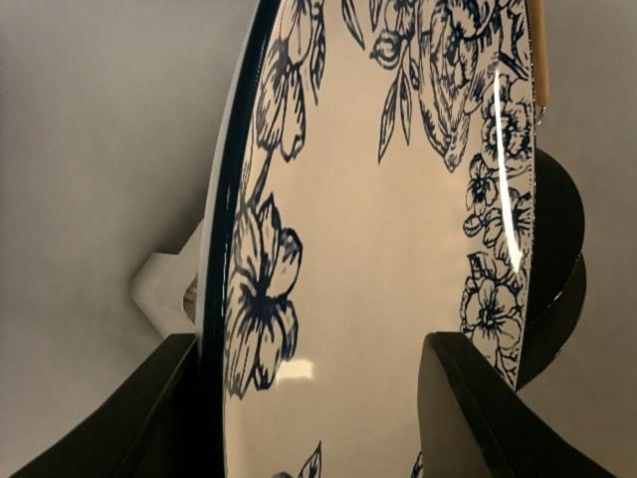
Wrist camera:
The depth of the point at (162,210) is 482 mm.
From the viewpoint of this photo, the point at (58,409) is 420 mm away.
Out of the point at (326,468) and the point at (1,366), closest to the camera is the point at (326,468).
